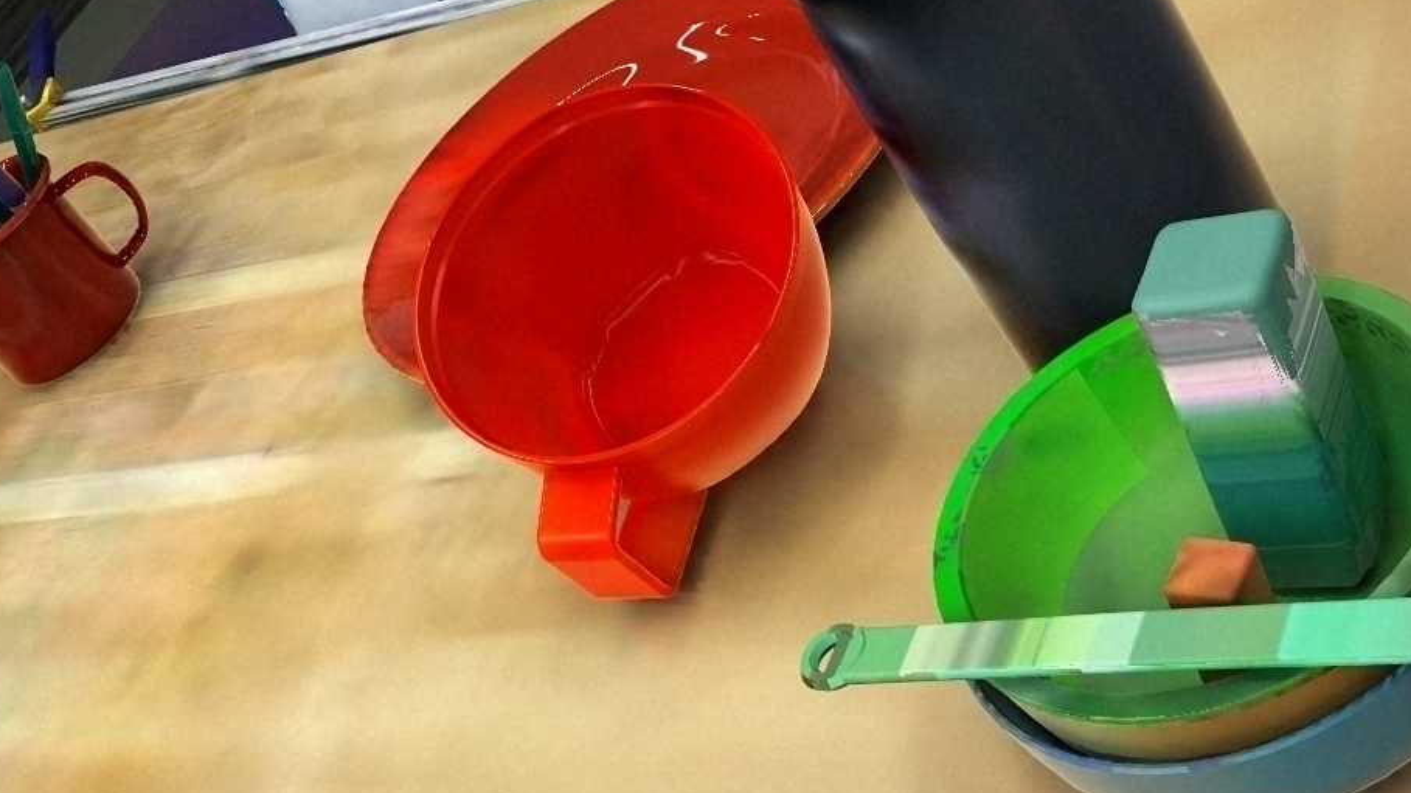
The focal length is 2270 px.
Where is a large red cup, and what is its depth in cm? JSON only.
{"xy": [666, 349], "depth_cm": 80.9}
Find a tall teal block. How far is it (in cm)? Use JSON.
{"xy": [1270, 357], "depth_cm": 54.1}
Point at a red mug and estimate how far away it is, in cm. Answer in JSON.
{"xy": [53, 317], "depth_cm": 109.2}
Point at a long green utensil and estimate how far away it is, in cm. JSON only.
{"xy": [1329, 641], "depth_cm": 50.1}
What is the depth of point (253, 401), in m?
0.993
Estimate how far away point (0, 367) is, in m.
1.122
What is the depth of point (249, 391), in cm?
100.1
